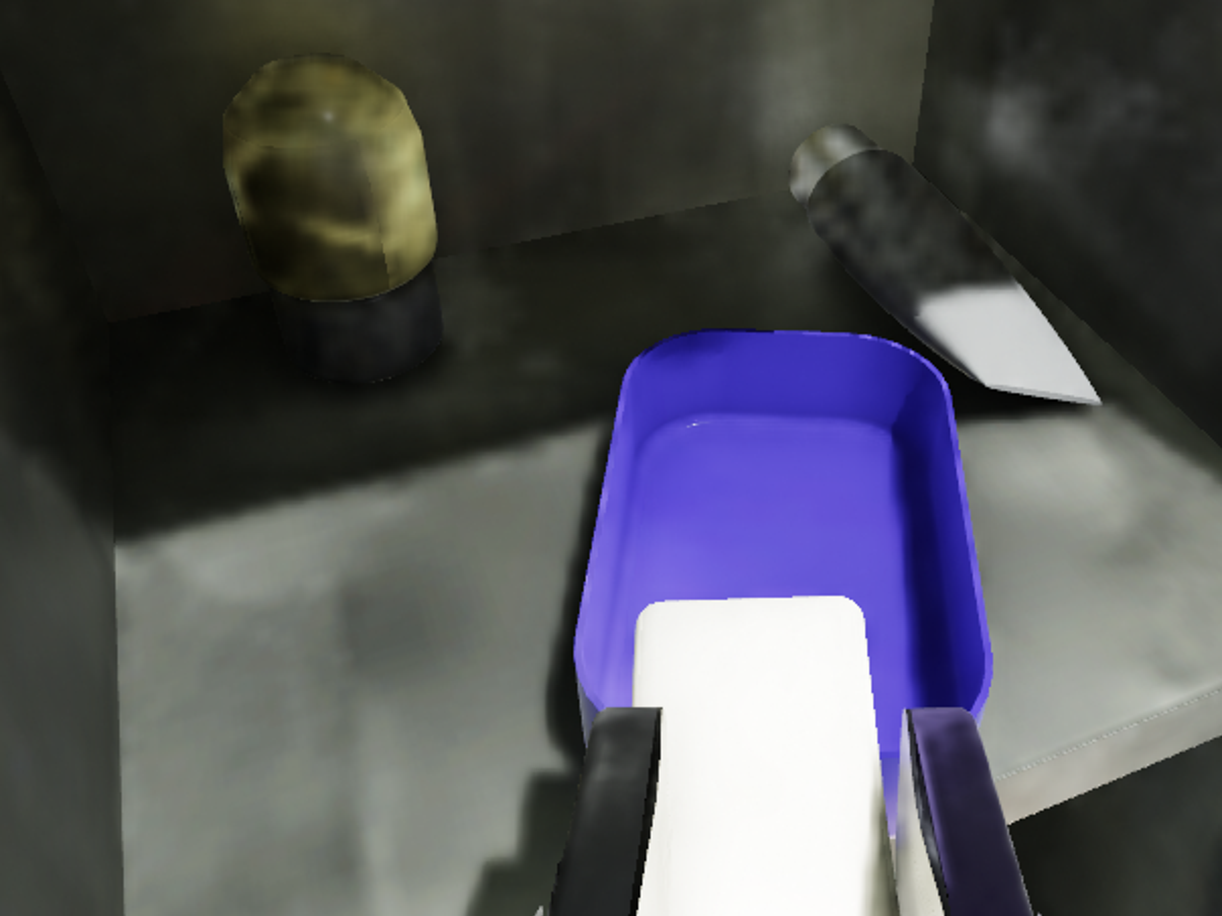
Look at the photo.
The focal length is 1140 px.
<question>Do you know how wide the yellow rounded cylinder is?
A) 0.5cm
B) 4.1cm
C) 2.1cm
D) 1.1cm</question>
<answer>B</answer>
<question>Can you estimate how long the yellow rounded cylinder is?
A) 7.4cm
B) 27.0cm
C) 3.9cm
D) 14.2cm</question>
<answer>A</answer>
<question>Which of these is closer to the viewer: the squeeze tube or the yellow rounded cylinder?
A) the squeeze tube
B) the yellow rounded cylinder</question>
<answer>B</answer>
